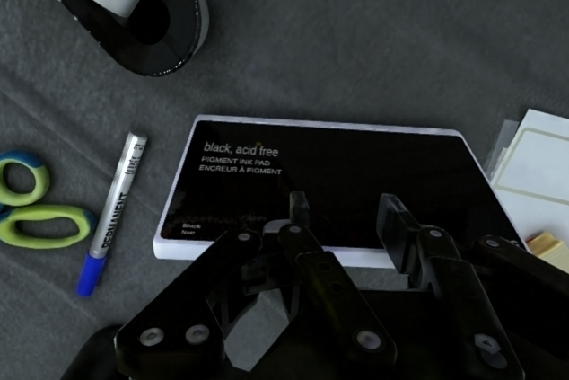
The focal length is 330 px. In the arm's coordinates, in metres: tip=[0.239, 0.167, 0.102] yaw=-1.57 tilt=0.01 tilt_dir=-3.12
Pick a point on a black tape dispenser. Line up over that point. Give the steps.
Black tape dispenser: at (167, 33)
Going straight down, the gripper lands at: (335, 192)
Error right in the picture ≈ -0.094 m
Error up in the picture ≈ 0.078 m
Picture right, in the arm's axes = (cos(yaw), sin(yaw)) = (cos(-1.57), sin(-1.57)) = (0.001, -1.000)
Picture up, in the arm's axes = (-sin(yaw), cos(yaw)) = (1.000, 0.001)
Move = error right * picture right + error up * picture up = -0.094 * (0.001, -1.000) + 0.078 * (1.000, 0.001) = (0.078, 0.094) m
Target = tip + move = (0.239, 0.167) + (0.078, 0.094) = (0.317, 0.261) m
Length of the move = sqrt(0.078^2 + 0.094^2) = 0.122 m
Lined up to begin with (within 0.02 m)? 0.122 >= 0.02, so no
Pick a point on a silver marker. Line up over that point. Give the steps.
Silver marker: at (118, 193)
Going straight down, the gripper lands at: (335, 192)
Error right in the picture ≈ -0.158 m
Error up in the picture ≈ -0.038 m
Picture right, in the arm's axes = (cos(yaw), sin(yaw)) = (cos(-1.57), sin(-1.57)) = (0.001, -1.000)
Picture up, in the arm's axes = (-sin(yaw), cos(yaw)) = (1.000, 0.001)
Move = error right * picture right + error up * picture up = -0.158 * (0.001, -1.000) + (-0.038) * (1.000, 0.001) = (-0.038, 0.158) m
Target = tip + move = (0.239, 0.167) + (-0.038, 0.158) = (0.201, 0.325) m
Length of the move = sqrt((-0.038)^2 + 0.158^2) = 0.163 m
Lined up to begin with (within 0.02 m)? 0.163 >= 0.02, so no
